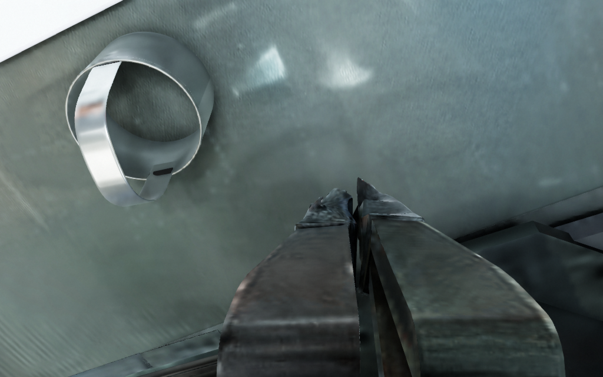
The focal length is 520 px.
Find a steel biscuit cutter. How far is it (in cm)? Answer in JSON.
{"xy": [121, 149], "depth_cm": 23.9}
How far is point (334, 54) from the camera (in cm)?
23.1
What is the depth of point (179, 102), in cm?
24.5
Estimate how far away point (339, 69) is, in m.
0.235
